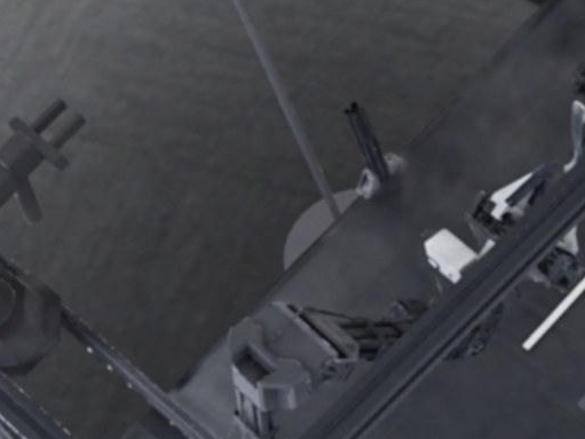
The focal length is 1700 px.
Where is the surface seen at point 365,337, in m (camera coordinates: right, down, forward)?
(0.077, 0.123, 1.783)

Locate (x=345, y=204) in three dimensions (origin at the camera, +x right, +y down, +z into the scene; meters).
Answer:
(0.098, -0.028, 3.172)

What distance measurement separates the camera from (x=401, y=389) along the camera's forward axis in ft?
3.219

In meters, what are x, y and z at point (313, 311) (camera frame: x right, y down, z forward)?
(0.021, 0.094, 1.756)

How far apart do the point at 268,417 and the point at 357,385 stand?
0.760 m

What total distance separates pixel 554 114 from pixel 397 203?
24.0 centimetres

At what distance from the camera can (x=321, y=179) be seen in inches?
114.39

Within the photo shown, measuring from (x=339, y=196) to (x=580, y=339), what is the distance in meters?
1.128

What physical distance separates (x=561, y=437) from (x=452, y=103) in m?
0.518

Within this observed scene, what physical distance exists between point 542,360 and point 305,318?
47.5 centimetres

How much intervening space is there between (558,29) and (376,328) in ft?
2.381

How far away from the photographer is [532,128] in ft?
7.483

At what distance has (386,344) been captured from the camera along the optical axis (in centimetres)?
178.6

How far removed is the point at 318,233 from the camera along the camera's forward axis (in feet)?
10.348

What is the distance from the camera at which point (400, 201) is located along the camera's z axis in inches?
89.60

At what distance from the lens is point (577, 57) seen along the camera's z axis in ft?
7.615

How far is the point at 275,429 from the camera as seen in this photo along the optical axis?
1.732 meters

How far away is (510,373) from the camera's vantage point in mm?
2106
